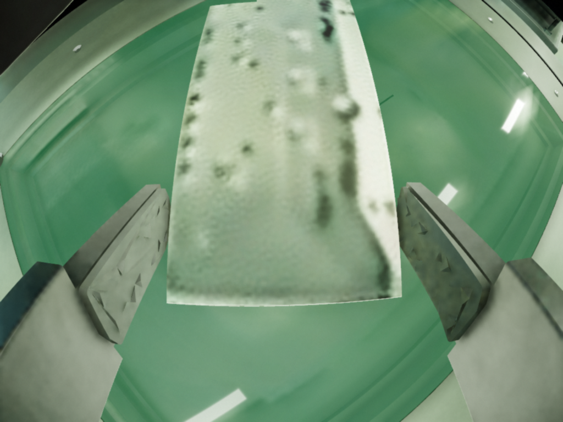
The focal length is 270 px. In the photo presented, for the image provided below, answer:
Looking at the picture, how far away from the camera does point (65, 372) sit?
26 mm

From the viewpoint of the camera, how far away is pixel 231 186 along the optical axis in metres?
0.069

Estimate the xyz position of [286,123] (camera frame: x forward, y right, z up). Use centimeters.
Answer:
(7.3, 0.1, 2.4)

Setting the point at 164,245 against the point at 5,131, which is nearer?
the point at 164,245

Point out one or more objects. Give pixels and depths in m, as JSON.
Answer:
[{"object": "small shiny metal plate", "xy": [261, 161], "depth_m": 0.070}]

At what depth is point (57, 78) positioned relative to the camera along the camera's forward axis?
0.113 meters

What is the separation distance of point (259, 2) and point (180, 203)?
8.4 cm

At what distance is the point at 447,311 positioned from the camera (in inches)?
1.67

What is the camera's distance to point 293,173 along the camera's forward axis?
0.228 ft

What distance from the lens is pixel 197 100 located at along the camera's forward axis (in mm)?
74

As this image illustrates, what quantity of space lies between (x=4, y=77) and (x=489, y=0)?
455mm

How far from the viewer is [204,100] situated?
0.244 feet

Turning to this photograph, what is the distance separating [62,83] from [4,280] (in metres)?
0.116

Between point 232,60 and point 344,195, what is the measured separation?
0.056 meters

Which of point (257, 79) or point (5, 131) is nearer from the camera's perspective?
point (257, 79)

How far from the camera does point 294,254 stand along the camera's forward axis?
6.5 cm

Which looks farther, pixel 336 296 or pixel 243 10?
pixel 243 10

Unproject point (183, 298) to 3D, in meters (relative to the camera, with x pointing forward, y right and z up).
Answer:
(0.062, -0.024, -0.022)
